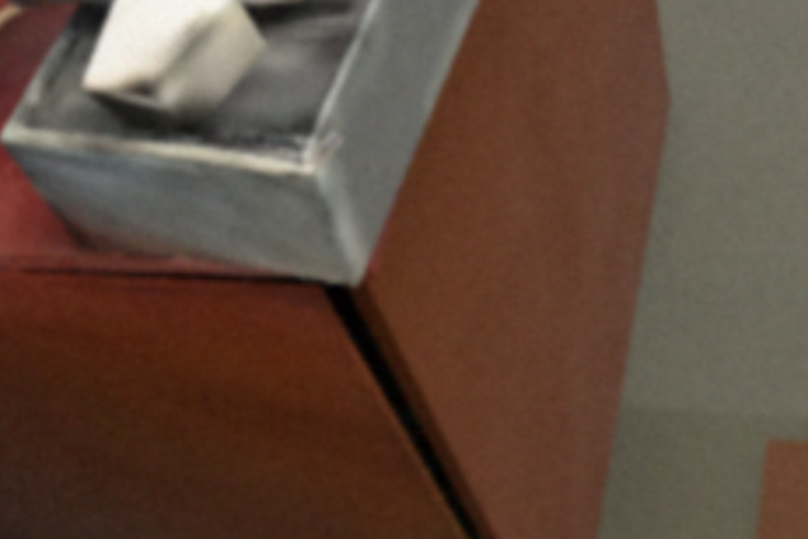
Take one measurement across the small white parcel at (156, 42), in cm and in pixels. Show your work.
Physical size ≈ 9.3 cm
Endpoints: (112, 4), (223, 99)
Size in the image = √((223 − 112)² + (99 − 4)²) = 146 px
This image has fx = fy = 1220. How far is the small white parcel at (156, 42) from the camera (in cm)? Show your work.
Distance = focal length × physical size ÷ size in the image = 1220 × 9.3 ÷ 146 = 77.7 cm
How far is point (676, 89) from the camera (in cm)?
219.1
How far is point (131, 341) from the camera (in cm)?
101.4
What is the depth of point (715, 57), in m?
2.203
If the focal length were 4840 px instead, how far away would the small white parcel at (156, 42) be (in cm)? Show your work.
Distance = focal length × physical size ÷ size in the image = 4840 × 9.3 ÷ 146 = 308.3 cm
